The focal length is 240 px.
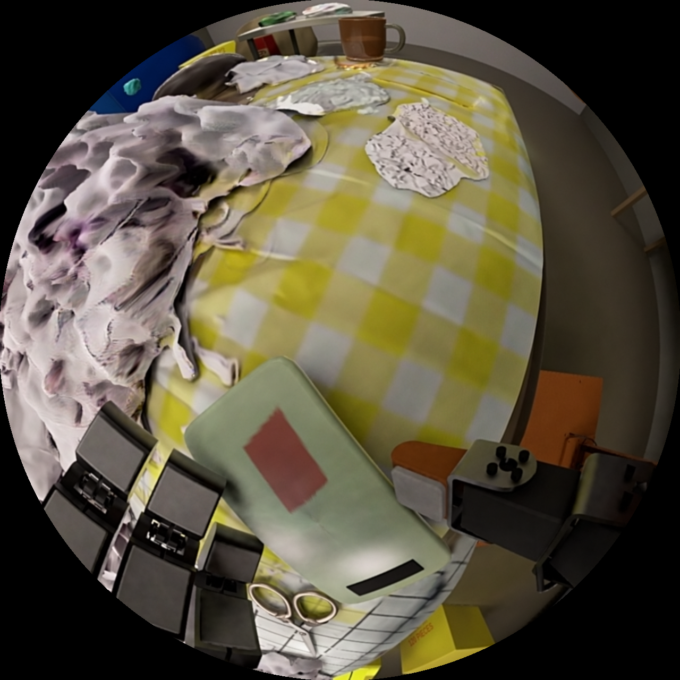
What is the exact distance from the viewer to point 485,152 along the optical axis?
14.5 centimetres

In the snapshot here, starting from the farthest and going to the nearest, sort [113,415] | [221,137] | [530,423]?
[530,423] → [221,137] → [113,415]

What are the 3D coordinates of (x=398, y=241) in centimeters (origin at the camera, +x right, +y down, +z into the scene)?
(3.8, -6.4, 14.1)

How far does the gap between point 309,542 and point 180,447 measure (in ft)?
0.40

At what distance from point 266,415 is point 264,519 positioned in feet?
0.19

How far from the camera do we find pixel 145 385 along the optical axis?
0.483 ft

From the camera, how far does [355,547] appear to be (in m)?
0.09

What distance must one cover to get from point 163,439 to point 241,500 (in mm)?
104

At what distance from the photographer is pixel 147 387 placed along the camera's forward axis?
147mm

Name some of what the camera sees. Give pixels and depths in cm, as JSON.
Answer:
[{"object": "phone", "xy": [298, 503], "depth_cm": 9.0}, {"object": "scissors", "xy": [265, 585], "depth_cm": 10.8}]

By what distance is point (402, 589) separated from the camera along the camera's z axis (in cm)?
10.7

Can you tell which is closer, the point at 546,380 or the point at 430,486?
the point at 430,486

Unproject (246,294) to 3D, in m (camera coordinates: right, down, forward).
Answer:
(-0.062, -0.031, 0.146)

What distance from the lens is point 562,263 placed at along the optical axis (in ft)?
2.70

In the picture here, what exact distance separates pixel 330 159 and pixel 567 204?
186.0 centimetres

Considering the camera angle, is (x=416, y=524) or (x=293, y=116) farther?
(x=293, y=116)

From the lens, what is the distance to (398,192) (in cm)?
14.6

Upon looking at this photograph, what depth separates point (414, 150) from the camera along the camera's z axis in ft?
0.49
